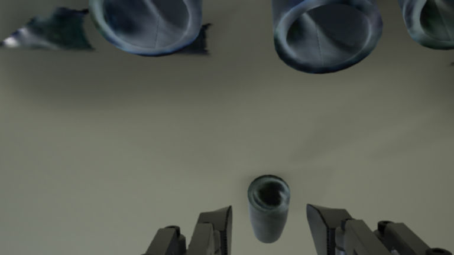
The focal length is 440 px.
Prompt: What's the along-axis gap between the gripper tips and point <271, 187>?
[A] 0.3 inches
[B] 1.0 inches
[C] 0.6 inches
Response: [B] 1.0 inches

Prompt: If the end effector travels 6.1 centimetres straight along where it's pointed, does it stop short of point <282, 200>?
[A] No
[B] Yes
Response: [A] No

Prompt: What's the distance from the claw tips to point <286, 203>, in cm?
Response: 1.3 centimetres

